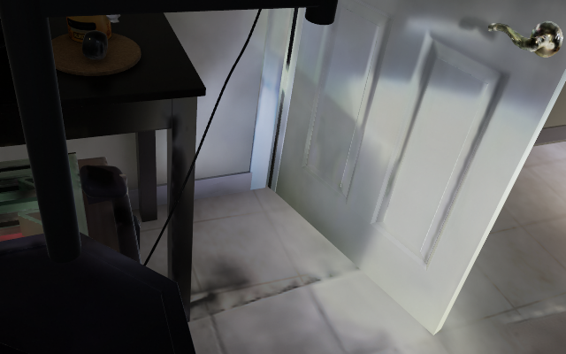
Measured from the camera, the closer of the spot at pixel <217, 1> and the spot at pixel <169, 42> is the spot at pixel <217, 1>.
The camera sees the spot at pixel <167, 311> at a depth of 452mm.
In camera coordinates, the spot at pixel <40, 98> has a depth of 381mm.
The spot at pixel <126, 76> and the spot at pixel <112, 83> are 36mm apart.
